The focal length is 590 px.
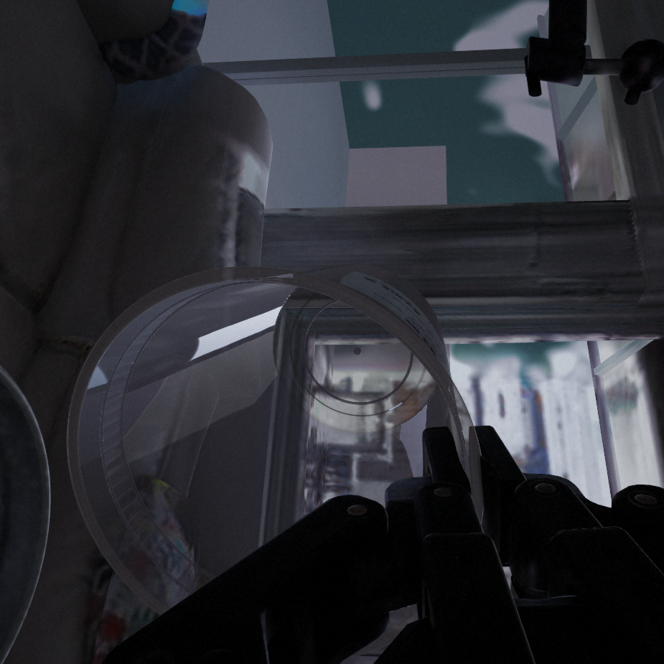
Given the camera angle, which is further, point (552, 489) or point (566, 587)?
point (552, 489)

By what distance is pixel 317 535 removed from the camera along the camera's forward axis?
0.11 m

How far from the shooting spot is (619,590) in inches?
3.17

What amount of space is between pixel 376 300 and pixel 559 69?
334 millimetres

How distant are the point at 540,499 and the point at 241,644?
65 mm

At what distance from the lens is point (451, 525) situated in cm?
10.7

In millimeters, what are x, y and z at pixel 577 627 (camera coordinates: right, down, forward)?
(36, 44, 83)

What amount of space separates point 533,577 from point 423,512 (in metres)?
0.03

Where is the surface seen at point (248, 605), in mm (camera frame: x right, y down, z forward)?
(-13, 42, 89)

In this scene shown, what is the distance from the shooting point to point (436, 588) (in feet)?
0.28

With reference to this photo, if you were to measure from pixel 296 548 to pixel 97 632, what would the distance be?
115.8 centimetres

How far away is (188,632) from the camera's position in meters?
0.09

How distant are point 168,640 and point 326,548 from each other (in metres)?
0.03

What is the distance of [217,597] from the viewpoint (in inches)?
3.61

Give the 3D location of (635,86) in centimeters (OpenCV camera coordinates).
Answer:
(21.5, -17.3, 40.8)

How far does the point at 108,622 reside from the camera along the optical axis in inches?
41.62

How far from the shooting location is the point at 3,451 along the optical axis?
17.7 centimetres

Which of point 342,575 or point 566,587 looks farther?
point 342,575

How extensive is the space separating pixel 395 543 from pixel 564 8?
0.41 m

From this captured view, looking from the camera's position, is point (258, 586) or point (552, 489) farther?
point (552, 489)

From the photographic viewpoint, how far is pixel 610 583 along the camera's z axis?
0.269 feet
